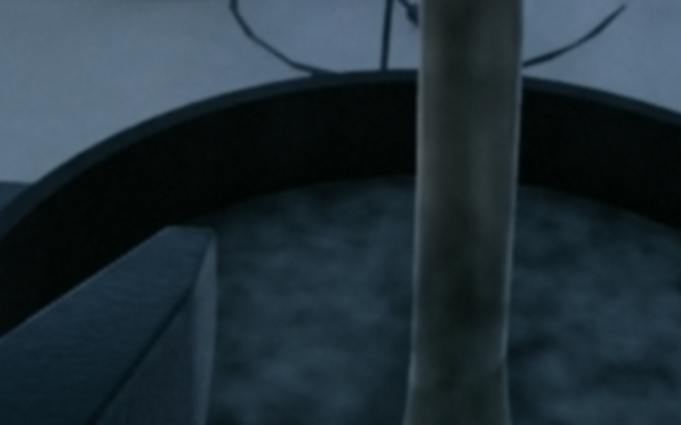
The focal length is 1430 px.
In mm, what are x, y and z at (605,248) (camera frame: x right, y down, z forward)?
(33, 5, 177)

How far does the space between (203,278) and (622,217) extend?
94 mm

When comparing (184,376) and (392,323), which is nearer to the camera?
(184,376)

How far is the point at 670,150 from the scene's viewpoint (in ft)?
0.584

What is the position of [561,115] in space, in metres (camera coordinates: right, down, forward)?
(0.028, -0.012, 0.182)

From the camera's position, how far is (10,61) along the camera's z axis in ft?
6.674

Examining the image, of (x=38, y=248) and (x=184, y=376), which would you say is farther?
(x=38, y=248)

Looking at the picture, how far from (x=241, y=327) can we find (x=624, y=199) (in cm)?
5.5

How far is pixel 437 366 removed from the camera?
0.447ft

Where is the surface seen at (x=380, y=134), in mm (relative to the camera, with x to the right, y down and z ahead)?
(5, -10, 186)

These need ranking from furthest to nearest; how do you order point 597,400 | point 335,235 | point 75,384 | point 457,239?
point 335,235 → point 597,400 → point 457,239 → point 75,384

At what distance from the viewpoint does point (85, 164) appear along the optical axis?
16.6 centimetres

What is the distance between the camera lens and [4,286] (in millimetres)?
157

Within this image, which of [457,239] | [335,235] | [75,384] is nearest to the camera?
[75,384]

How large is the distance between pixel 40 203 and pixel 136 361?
3.19 inches

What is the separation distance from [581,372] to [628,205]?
1.34 inches

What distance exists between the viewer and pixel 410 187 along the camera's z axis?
187 mm

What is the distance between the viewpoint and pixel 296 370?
15.7 centimetres

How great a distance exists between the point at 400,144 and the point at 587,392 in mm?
47

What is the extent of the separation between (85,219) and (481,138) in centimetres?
6.4

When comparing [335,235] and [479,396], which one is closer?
[479,396]

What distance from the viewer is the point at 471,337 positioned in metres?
0.133

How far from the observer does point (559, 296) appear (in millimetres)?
169
